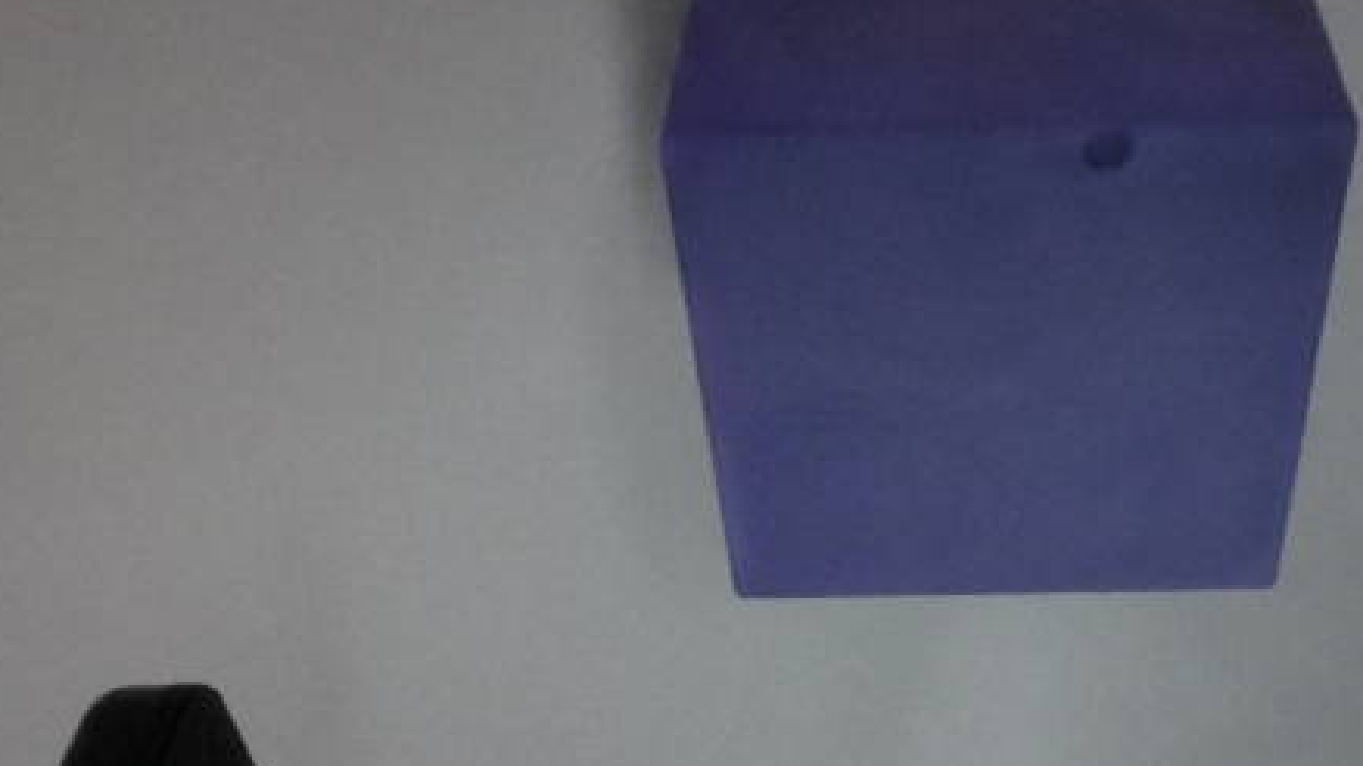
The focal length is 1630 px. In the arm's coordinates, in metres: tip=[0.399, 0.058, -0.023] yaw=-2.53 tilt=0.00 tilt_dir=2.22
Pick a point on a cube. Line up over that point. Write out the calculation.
Cube: at (1103, 291)
Going straight down, the gripper lands at: (936, 242)
Offset right in the picture ~ 0.015 m
Offset up in the picture ~ -0.006 m
Picture right, in the arm's axes = (cos(yaw), sin(yaw)) = (cos(-2.53), sin(-2.53)) = (-0.819, -0.574)
Picture up, in the arm's axes = (-sin(yaw), cos(yaw)) = (0.574, -0.819)
Move = offset right * picture right + offset up * picture up = 0.015 * (-0.819, -0.574) + (-0.006) * (0.574, -0.819) = (-0.016, -0.004) m
Goal = tip + move = (0.399, 0.058) + (-0.016, -0.004) = (0.383, 0.054) m
Length of the move = sqrt((-0.016)**2 + (-0.004)**2) = 0.016 m
Lined up to begin with (within 0.02 m)? 0.016 < 0.02, so yes
